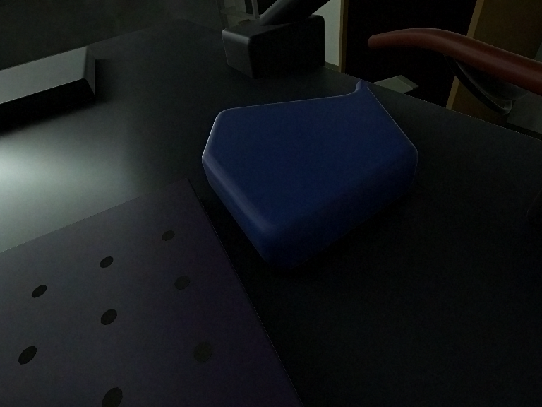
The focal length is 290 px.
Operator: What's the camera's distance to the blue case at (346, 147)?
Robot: Close to 4.9 in.
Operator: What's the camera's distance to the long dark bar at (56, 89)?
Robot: Close to 11.2 in.
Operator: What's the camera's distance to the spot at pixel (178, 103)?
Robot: Close to 10.0 in.
